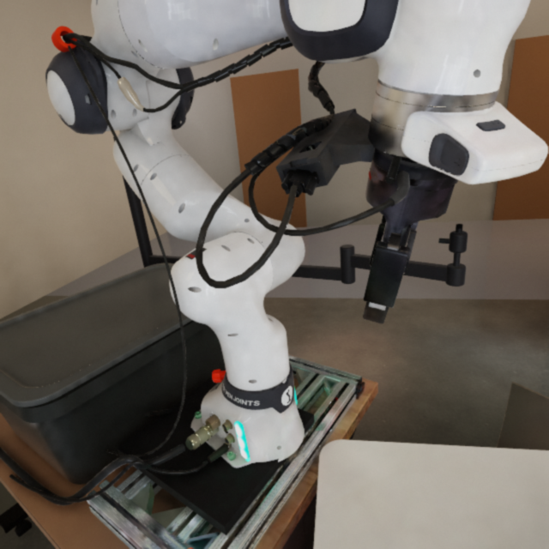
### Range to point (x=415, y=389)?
Approximately 187.3 cm

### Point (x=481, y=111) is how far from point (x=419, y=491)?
Approximately 56.6 cm

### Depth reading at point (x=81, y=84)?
Approximately 46.3 cm

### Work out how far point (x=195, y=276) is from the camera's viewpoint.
Approximately 45.1 cm

